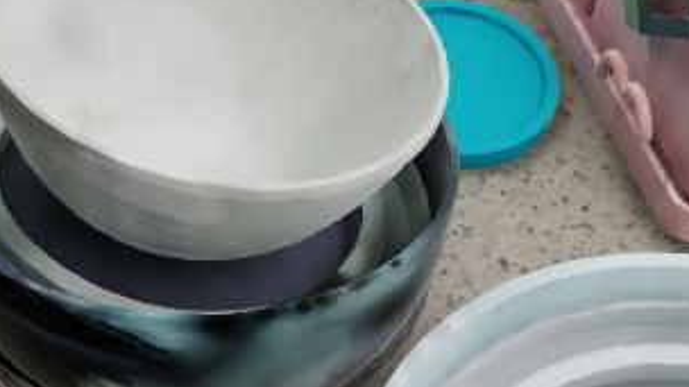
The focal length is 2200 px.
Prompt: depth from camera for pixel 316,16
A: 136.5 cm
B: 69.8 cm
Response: B: 69.8 cm

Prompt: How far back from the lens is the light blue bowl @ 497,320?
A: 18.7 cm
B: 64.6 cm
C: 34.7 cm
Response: B: 64.6 cm

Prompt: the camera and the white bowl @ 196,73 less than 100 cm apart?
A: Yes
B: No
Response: A: Yes

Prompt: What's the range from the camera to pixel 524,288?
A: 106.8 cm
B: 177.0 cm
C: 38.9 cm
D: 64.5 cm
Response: D: 64.5 cm

